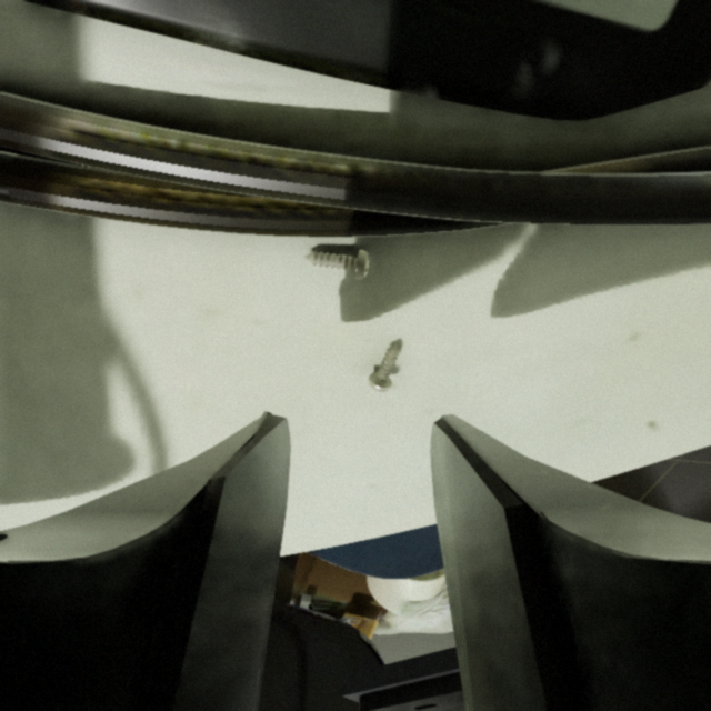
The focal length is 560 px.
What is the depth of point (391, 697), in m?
0.35
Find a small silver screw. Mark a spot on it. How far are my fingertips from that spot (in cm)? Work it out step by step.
Where the fingertips would meet: at (356, 410), depth ~ 11.8 cm
Small silver screw: at (383, 373), depth ~ 15.0 cm
Ahead = object depth - fingertip depth = 15.0 - 11.8 = 3.2 cm
Right of the fingertips ~ 0.7 cm
Down from the fingertips ~ -0.7 cm
Total distance = sqrt(ahead**2 + right**2 + down**2) = sqrt(3.2**2 + 0.7**2 + (-0.7)**2) = 3.3 cm
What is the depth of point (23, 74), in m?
0.10
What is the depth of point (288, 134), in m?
0.11
